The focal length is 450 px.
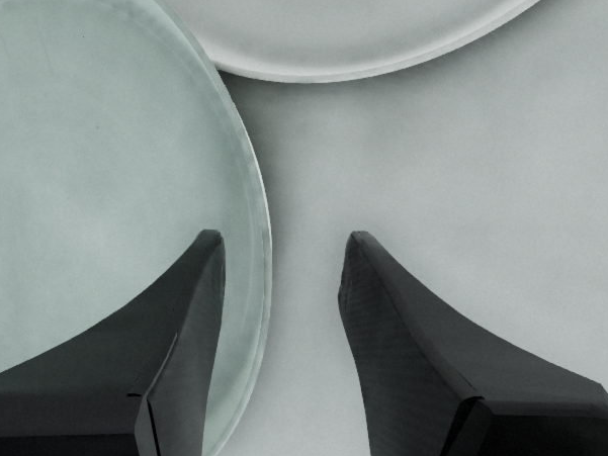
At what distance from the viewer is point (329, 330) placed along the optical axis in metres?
0.15

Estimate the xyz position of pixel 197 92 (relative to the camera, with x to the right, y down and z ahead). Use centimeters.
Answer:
(-3.1, -3.9, 12.9)

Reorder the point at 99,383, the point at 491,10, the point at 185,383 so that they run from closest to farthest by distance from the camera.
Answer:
the point at 99,383 < the point at 185,383 < the point at 491,10

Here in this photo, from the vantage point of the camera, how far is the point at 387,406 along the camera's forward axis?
82mm

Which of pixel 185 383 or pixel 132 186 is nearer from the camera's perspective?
pixel 185 383

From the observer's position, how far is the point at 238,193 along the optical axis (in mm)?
130

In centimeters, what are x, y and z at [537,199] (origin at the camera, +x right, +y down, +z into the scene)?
(6.8, -0.8, 13.2)

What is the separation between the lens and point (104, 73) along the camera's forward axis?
0.453ft

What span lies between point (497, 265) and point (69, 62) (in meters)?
0.15

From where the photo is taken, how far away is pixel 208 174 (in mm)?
132

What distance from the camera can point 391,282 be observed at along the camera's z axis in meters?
0.09

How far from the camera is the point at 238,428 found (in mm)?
160

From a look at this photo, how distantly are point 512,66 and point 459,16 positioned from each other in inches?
0.84

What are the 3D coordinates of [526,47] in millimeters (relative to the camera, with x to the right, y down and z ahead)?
(65, -53, 130)

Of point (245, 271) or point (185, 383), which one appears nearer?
point (185, 383)

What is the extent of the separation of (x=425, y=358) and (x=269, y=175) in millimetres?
99

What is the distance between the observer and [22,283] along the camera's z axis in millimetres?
165

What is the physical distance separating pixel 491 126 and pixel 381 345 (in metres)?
0.08

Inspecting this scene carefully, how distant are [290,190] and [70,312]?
0.09 m

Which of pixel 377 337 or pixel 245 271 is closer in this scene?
pixel 377 337

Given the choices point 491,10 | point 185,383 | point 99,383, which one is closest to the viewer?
point 99,383

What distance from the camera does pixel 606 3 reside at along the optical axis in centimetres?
12.5

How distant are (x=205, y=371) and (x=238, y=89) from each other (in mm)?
96
